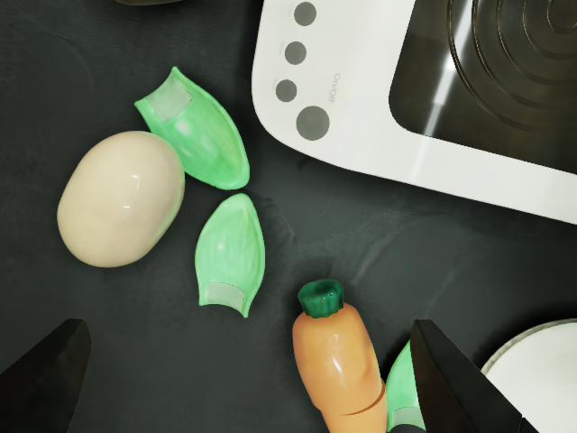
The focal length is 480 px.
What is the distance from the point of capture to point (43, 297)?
232 mm

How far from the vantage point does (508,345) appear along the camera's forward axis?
0.779 feet

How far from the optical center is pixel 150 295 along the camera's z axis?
234 millimetres

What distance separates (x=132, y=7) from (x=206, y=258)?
114 mm

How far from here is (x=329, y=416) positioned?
0.222 metres

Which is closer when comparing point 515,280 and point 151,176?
point 151,176

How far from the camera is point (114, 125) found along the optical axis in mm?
215

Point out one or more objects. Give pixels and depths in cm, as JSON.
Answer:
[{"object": "toy egg", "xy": [121, 193], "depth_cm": 17.9}, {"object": "toy carrot", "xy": [342, 354], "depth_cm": 20.7}, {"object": "husk leaf", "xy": [222, 244], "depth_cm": 22.8}, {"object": "toy plate", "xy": [494, 358], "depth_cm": 23.9}]

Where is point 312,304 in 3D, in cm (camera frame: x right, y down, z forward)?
(1.0, 3.9, 21.1)

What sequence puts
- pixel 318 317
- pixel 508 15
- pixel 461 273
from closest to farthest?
pixel 508 15, pixel 318 317, pixel 461 273

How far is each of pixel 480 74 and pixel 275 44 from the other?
0.079 metres

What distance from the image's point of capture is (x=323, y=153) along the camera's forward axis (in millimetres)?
189

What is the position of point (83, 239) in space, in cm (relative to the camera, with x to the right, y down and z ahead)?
(-7.9, 0.9, 18.4)

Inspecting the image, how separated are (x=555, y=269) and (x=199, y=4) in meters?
0.211

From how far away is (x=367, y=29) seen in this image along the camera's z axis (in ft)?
0.584

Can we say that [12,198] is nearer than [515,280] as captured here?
Yes

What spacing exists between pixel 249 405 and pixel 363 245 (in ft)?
0.339

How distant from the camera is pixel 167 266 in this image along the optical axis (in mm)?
231
